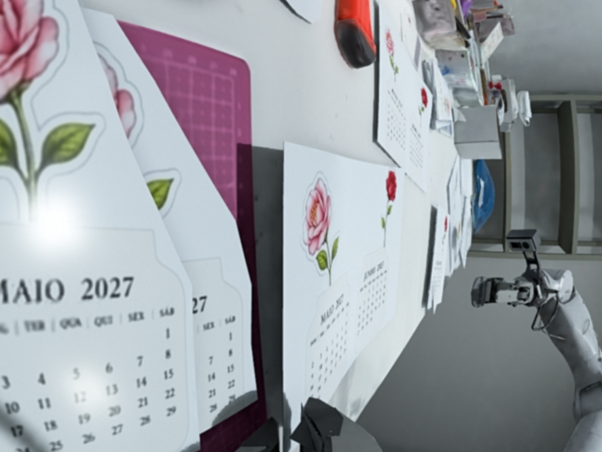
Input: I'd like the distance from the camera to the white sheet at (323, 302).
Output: Around 15.5 cm.
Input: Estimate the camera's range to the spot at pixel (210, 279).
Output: I'd say 10.1 cm.
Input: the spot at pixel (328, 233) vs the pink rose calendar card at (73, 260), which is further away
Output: The farther one is the spot at pixel (328, 233).
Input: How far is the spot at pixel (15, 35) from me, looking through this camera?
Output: Roughly 4.1 cm from the viewpoint.
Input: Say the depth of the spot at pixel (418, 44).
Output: 40.0 cm or so.
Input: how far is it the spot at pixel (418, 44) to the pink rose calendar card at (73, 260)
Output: approx 48.7 cm
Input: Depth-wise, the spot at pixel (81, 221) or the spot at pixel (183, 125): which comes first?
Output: It's the spot at pixel (81, 221).
